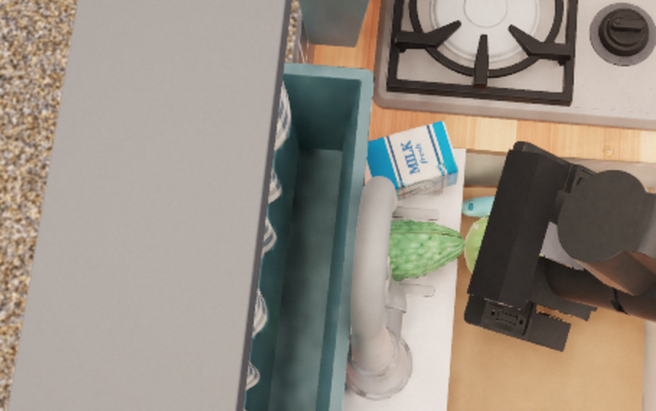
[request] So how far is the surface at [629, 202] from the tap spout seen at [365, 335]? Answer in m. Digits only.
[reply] 0.162
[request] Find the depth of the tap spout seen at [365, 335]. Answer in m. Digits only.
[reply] 0.618
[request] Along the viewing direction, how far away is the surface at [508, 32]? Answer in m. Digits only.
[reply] 0.838
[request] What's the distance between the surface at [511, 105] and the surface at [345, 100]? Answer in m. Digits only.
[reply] 0.177
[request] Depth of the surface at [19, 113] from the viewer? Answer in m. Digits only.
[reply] 1.434
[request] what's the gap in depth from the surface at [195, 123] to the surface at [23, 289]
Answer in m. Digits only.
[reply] 1.080
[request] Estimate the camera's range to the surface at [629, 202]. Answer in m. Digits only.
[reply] 0.635
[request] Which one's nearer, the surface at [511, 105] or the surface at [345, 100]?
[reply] surface at [345, 100]
